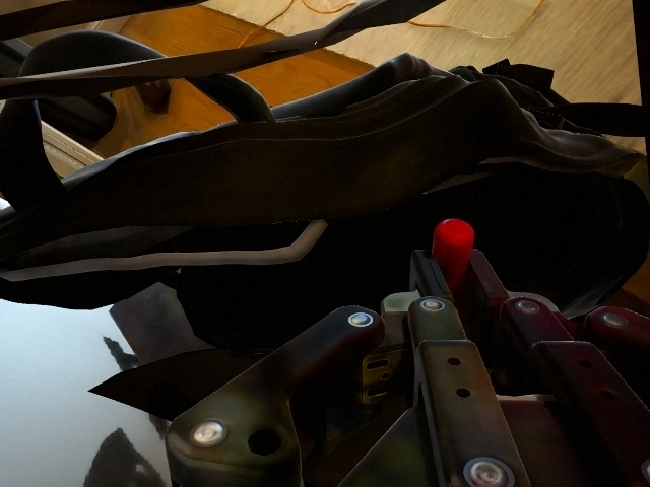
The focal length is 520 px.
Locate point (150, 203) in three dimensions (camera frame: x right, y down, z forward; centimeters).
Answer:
(-5.1, -1.2, 15.2)

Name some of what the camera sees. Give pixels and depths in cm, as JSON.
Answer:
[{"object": "black backpack", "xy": [220, 176], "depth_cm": 14.4}]

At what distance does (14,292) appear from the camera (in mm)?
257

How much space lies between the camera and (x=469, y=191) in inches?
19.19

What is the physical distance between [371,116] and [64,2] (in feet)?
0.28

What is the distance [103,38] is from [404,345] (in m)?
0.12

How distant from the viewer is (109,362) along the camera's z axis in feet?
2.05

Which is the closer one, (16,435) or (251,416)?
(251,416)

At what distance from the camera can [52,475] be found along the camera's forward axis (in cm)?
39.8

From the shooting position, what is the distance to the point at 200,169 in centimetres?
14.8

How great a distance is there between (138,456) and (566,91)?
1.30m

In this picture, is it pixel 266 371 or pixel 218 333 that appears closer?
pixel 266 371

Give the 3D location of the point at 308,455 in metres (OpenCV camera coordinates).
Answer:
(-0.004, 0.045, 0.111)

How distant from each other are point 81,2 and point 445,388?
8.6 cm

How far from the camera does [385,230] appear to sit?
516 millimetres

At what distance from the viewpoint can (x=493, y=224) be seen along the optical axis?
1.508ft

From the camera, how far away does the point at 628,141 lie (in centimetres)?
119.5

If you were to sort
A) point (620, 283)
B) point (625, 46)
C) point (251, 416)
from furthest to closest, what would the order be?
point (625, 46)
point (620, 283)
point (251, 416)
